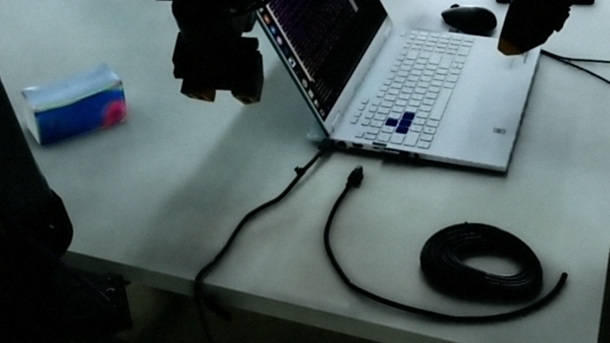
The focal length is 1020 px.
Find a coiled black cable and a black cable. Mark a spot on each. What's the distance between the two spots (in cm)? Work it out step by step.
Coiled black cable: pixel (464, 242), depth: about 116.6 cm
Black cable: pixel (454, 319), depth: about 107.3 cm
Difference in the image plane: about 6.9 cm
Depth difference = 116.6 - 107.3 = 9.3 cm
Total distance = sqrt(difference in the image plane^2 + depth difference^2) = sqrt(6.9^2 + 9.3^2) = 11.6 cm
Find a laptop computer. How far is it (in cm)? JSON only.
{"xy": [324, 27], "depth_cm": 146.1}
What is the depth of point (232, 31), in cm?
111.7
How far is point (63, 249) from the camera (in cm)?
106.8
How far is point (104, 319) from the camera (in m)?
1.098
